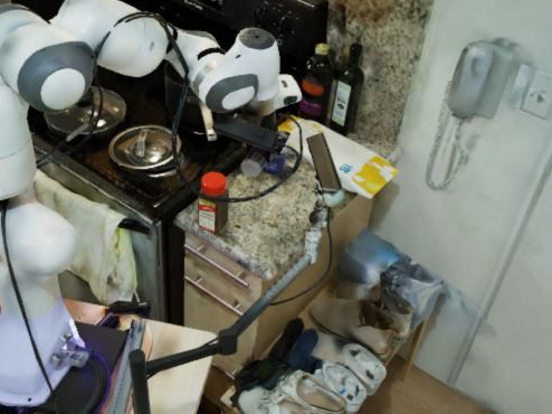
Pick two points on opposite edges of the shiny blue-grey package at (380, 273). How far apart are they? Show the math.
Real size ≈ 30.2 cm
Endpoints: (341, 250), (434, 305)
Apparent size = √((434 − 341)² + (305 − 250)²) = 108 px
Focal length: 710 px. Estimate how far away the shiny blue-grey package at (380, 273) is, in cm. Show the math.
Depth = focal length × real size ÷ apparent size = 710 × 30.2 ÷ 108 = 198.5 cm
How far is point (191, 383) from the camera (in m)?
1.481
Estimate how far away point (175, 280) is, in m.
1.874
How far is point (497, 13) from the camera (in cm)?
162.1
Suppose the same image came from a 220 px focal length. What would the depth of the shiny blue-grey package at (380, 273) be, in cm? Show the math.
Depth = focal length × real size ÷ apparent size = 220 × 30.2 ÷ 108 = 61.5 cm
